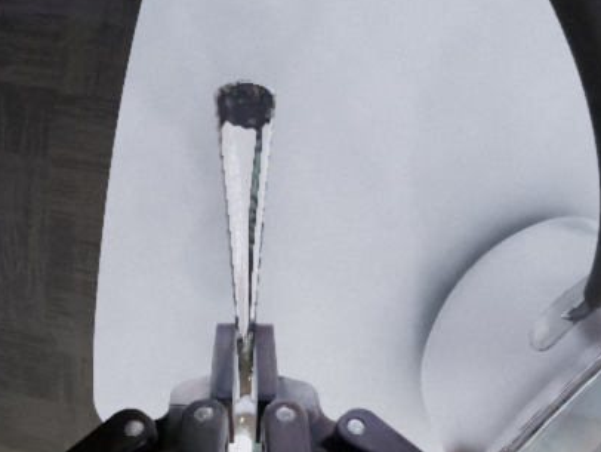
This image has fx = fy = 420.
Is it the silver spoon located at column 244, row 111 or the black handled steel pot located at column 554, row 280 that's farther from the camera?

The black handled steel pot

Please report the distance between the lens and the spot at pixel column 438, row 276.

0.211 m

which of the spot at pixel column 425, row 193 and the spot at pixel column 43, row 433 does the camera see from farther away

The spot at pixel column 43, row 433

